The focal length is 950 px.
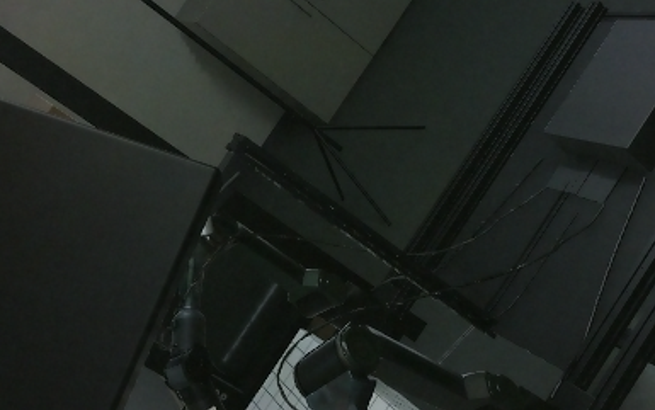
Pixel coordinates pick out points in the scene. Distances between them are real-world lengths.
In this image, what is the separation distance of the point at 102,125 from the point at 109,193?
186.4 cm

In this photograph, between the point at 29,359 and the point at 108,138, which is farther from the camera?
the point at 108,138

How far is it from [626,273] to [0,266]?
1044mm

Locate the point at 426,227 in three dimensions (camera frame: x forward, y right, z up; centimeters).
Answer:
(197.1, 20.5, -4.6)

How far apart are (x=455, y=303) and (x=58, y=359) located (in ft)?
3.243

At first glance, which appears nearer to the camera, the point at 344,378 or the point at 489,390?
the point at 344,378

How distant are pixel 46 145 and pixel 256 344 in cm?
219.4

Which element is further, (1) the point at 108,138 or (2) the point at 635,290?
(2) the point at 635,290

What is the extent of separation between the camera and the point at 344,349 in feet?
3.673

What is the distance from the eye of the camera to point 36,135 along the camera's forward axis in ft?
2.624

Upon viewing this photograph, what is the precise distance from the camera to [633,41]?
5.569 ft

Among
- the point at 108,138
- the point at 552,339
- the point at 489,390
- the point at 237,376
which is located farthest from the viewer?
the point at 237,376

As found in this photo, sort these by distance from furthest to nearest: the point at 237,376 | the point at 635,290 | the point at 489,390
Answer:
the point at 237,376
the point at 635,290
the point at 489,390

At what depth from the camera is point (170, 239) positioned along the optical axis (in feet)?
2.500

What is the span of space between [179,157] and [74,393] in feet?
0.694

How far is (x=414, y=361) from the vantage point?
49.02 inches

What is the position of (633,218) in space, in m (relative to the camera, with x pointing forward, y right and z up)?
(1.550, 0.499, -0.022)

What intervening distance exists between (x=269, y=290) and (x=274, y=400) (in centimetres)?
88.3

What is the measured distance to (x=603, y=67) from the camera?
1726 millimetres

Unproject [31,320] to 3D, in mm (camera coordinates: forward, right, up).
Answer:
(731, -230, -90)

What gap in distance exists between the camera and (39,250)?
2.479ft

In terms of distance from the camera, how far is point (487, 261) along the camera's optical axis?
70.35 inches

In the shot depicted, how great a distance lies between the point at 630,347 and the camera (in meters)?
1.378
